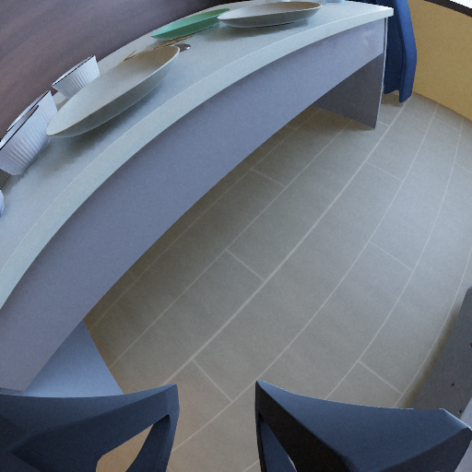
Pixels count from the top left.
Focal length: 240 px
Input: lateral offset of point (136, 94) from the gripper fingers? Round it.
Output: left: 9 centimeters
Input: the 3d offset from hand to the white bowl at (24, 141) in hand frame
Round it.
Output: left: 27 centimeters, up: 20 centimeters, forward: 11 centimeters
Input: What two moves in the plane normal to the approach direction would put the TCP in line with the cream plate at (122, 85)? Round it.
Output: left: 15 centimeters, up: 30 centimeters
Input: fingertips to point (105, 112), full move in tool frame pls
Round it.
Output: left: 11 centimeters, up: 19 centimeters, forward: 8 centimeters
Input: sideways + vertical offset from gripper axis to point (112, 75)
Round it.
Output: left: 18 centimeters, up: 33 centimeters
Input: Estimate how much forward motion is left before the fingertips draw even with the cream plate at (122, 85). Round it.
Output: 16 centimeters
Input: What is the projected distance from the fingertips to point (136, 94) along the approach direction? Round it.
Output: 9 centimeters
